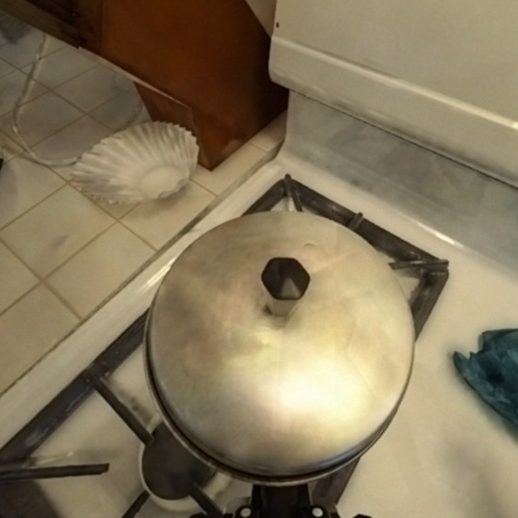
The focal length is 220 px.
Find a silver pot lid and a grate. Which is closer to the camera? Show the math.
Silver pot lid: at (277, 302), depth ≈ 9.6 cm
Grate: at (438, 281), depth ≈ 26.8 cm
Compare the depths: 9.6 < 26.8
Closer: silver pot lid
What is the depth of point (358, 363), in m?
0.112
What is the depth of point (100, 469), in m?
0.180
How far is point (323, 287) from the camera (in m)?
0.129
